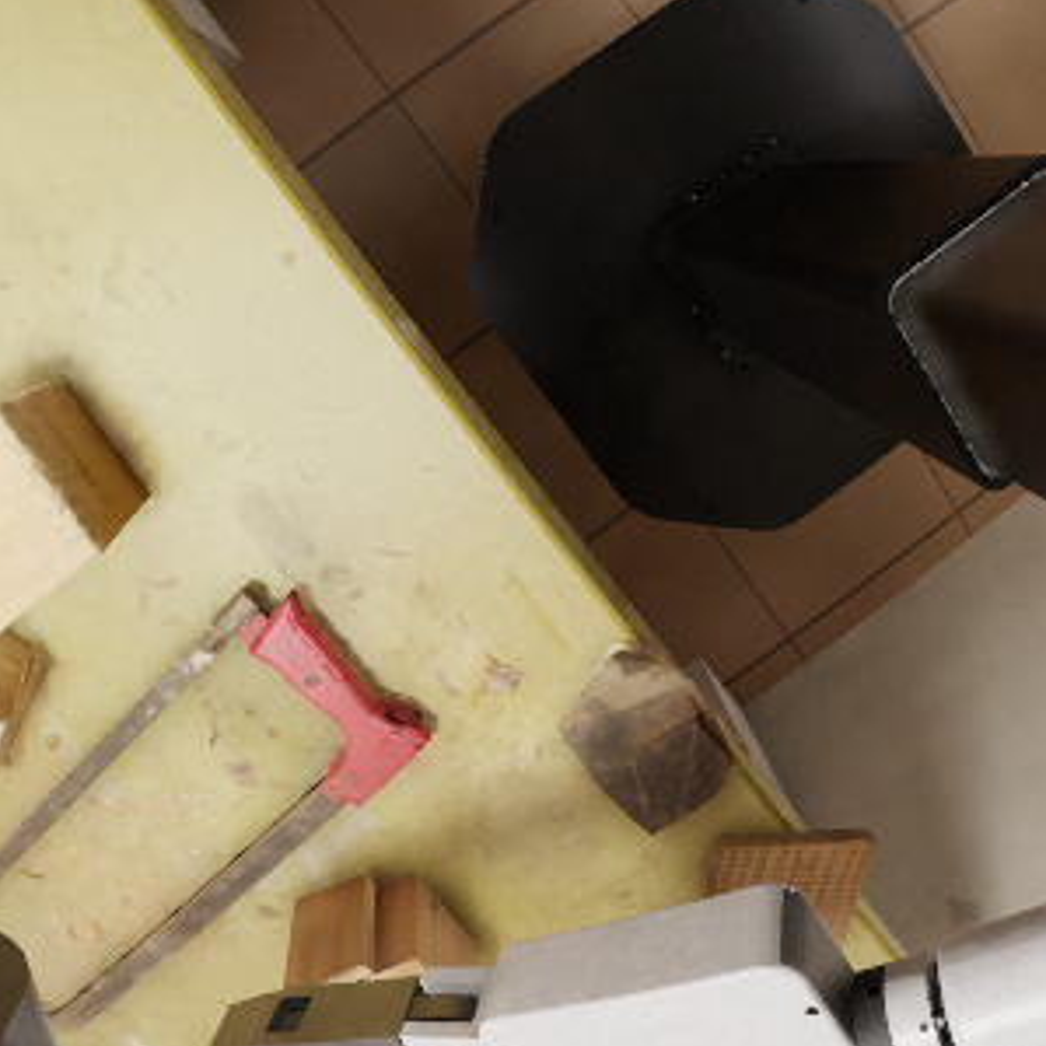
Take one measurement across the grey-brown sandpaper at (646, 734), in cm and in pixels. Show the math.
True size ≈ 7.4 cm
Opposite edges: (593, 779), (698, 692)
Size in the image = √((698 - 593)² + (779 - 692)²) = 136 px
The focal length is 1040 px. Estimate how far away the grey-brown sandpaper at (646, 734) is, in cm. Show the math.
Depth = focal length · true size / size in the image = 1040 · 7.4 / 136 = 56.6 cm
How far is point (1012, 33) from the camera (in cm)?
125.3
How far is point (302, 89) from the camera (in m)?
1.194
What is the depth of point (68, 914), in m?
0.536
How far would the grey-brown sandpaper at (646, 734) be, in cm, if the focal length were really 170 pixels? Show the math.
Depth = focal length · true size / size in the image = 170 · 7.4 / 136 = 9.2 cm
